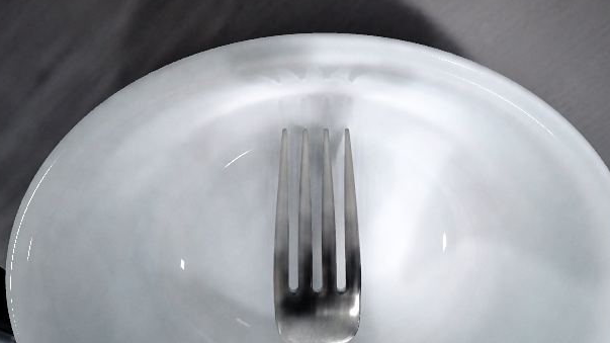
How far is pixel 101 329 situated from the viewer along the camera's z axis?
0.141 metres

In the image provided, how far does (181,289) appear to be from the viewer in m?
0.165

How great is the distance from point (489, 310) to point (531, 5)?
0.094 meters

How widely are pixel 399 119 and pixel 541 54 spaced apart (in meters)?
0.046

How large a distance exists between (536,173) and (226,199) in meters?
0.091

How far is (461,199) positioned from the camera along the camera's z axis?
149 millimetres

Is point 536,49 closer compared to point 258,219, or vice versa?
point 536,49

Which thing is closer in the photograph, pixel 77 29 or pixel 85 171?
pixel 85 171

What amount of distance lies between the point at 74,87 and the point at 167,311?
0.078 m

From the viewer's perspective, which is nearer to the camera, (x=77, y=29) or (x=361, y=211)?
(x=77, y=29)

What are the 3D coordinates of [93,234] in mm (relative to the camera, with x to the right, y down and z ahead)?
(-56, 17, 127)

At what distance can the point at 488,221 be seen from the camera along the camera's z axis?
146 mm

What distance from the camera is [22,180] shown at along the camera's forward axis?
15.7cm

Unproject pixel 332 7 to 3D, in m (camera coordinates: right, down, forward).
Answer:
(0.008, -0.045, 0.132)

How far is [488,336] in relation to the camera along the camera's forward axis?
0.510 ft

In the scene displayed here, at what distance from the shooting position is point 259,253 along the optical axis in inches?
6.46

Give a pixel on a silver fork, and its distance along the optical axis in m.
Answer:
[305,322], 0.132 m

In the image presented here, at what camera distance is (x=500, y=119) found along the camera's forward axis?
0.325 ft
